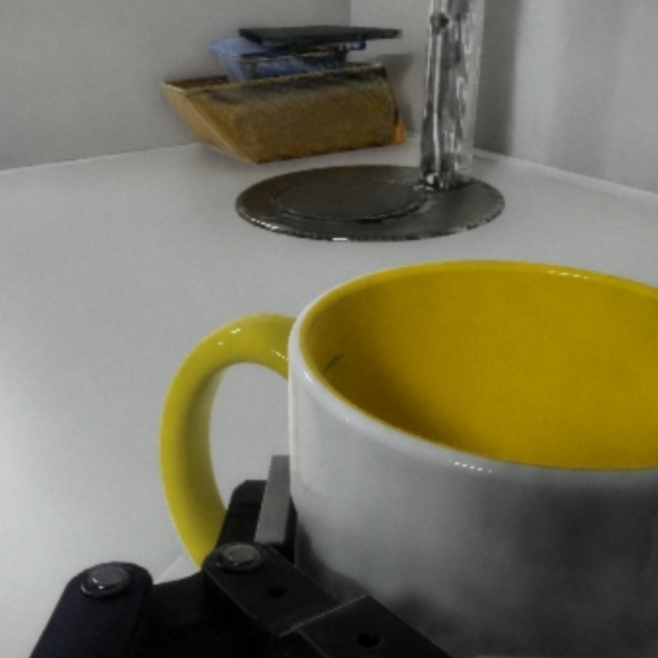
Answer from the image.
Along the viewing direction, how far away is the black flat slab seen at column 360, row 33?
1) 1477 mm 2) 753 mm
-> 2) 753 mm
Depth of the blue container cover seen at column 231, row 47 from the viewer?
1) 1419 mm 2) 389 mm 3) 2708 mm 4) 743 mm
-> 4) 743 mm
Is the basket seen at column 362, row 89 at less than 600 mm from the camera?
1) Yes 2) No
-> 2) No
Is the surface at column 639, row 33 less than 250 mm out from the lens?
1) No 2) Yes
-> 1) No
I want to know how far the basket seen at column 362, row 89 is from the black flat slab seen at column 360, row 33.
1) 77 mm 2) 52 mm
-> 2) 52 mm
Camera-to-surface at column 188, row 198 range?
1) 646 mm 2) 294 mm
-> 1) 646 mm
